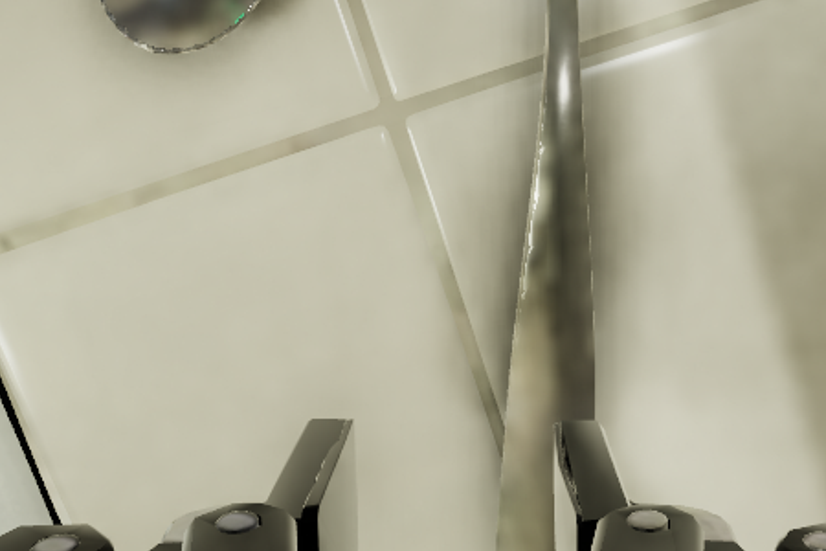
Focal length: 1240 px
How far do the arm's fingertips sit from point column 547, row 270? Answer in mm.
Looks like 44 millimeters.
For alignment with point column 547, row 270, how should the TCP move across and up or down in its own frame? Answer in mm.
Go 15 millimeters right and 25 millimeters up.
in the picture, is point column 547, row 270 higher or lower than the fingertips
Point column 547, row 270 is higher in the picture.
